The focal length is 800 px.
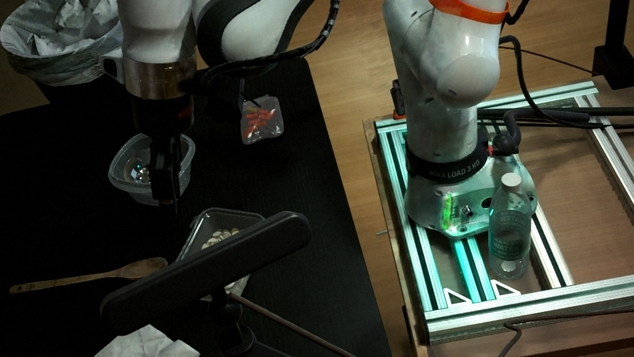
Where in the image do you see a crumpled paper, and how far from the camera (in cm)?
[73, 19], 175.9 cm

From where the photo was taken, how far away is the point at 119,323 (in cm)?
58.7

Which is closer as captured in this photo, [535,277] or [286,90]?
[535,277]

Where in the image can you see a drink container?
(507, 220)

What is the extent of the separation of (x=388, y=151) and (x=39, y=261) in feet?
2.332

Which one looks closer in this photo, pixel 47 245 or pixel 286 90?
pixel 47 245

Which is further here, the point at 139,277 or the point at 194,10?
the point at 139,277

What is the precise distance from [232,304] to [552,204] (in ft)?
2.955

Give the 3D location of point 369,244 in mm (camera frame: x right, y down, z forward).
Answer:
(157, 198, 2387)

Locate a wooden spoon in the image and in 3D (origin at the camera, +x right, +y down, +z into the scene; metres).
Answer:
[147,266], at (-0.319, 0.166, 1.495)

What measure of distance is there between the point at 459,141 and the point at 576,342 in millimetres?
348

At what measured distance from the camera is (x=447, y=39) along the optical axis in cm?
105.4

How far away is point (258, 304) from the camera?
1401 millimetres

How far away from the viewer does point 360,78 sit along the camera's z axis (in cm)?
297.4

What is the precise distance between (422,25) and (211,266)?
0.606 m

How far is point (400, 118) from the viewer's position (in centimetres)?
155.9

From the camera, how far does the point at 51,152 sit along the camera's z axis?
1.797 meters

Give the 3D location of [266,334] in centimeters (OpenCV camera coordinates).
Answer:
(-8.6, 26.5, 135.3)

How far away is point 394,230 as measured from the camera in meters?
1.406

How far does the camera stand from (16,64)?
64.21 inches
